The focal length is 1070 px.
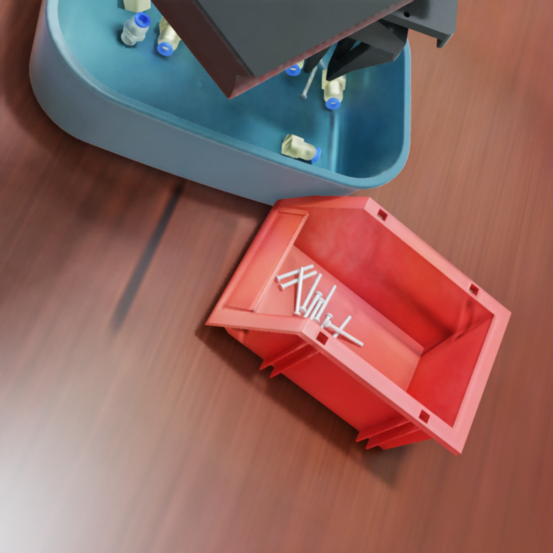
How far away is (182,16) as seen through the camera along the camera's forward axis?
27.3 centimetres

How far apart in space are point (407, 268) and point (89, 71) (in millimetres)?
231

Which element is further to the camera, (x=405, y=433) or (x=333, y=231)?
(x=333, y=231)

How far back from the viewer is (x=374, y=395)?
0.622 m

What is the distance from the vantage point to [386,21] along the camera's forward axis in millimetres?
630

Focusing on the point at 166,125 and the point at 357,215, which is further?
the point at 357,215

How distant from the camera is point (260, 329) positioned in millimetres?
604

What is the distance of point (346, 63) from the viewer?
670 millimetres

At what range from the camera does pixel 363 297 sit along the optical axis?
70.4 centimetres

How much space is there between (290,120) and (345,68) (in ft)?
0.224

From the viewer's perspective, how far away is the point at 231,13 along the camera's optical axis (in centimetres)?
25.8

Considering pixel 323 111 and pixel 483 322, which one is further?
pixel 323 111

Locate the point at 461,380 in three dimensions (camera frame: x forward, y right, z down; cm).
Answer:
(64.7, 11.1, 6.3)

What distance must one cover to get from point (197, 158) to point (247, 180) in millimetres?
37

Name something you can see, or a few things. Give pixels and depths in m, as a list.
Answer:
- grey push fitting (136, 31): 0.667 m
- beige connector (304, 152): 0.712 m

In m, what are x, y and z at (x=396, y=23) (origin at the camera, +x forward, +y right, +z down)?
(0.618, 0.069, -0.146)

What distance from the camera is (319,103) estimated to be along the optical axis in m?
0.751

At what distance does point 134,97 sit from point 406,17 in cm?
17.6
